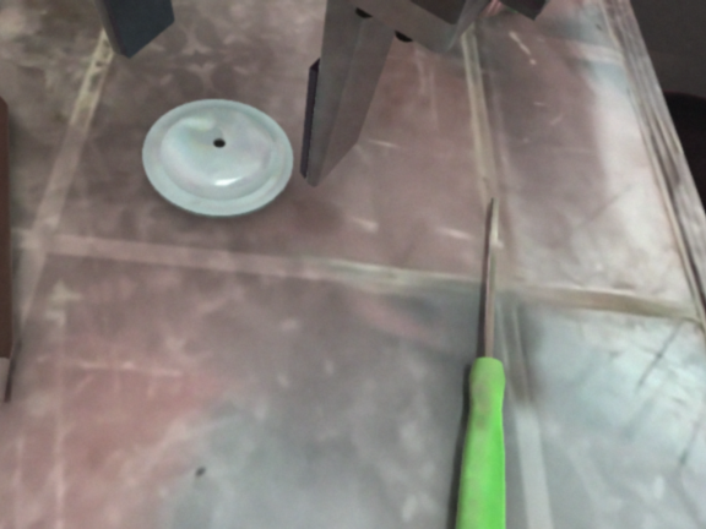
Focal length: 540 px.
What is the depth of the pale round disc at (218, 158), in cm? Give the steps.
Actual span ≈ 5.0 cm
Opposite edges: (142, 158), (292, 158)
Span in pixels = 292 - 142 = 150 px
Depth = focal length · actual span / span in pixels = 540 · 5.0 / 150 = 18.0 cm
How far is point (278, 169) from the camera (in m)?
0.18
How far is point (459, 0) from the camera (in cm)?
7.5
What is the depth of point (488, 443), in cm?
14.1
